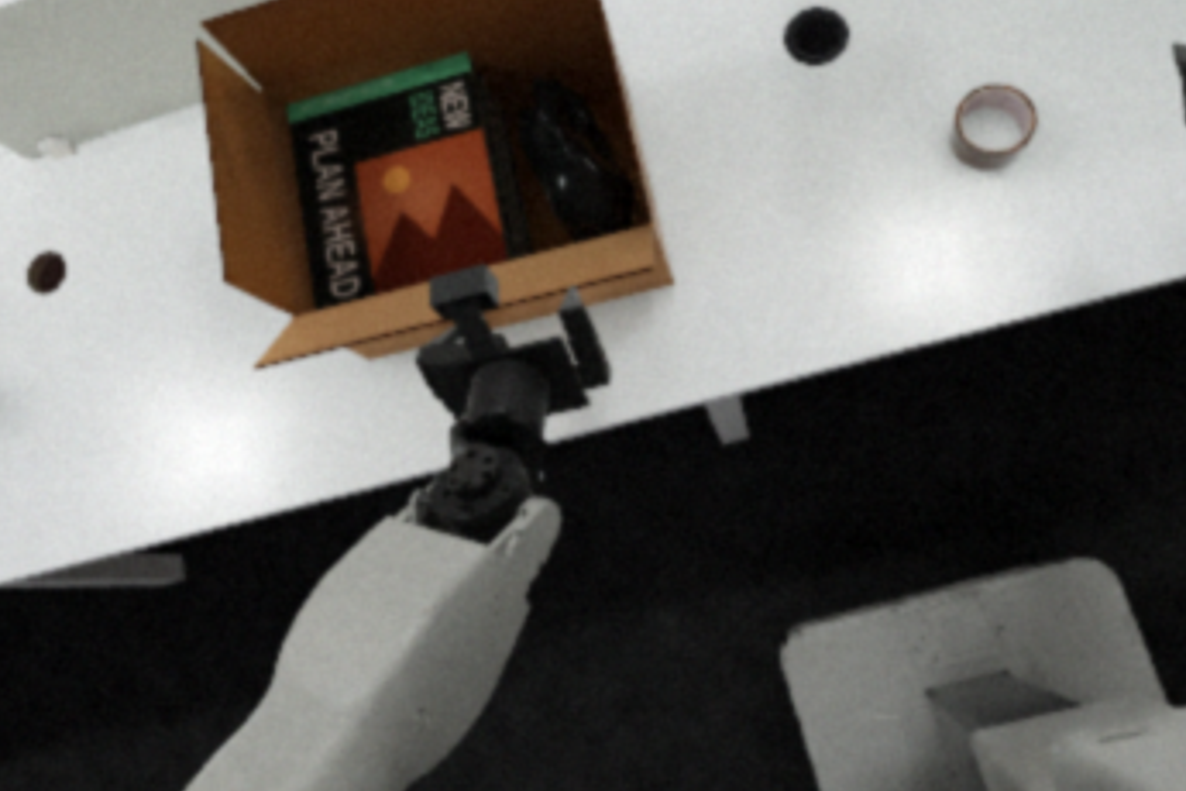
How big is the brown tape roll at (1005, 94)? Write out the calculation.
Real size ≈ 9.8 cm
Opposite edges: (971, 167), (1012, 86)
Size in the image = √((1012 − 971)² + (167 − 86)²) = 91 px
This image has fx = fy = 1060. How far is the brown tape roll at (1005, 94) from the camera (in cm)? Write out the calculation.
Depth = focal length × real size ÷ size in the image = 1060 × 9.8 ÷ 91 = 114.2 cm
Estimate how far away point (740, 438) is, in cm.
192.6
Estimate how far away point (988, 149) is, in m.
1.180
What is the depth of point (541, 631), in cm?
194.7
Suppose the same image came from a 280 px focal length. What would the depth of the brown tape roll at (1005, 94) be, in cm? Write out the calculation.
Depth = focal length × real size ÷ size in the image = 280 × 9.8 ÷ 91 = 30.2 cm
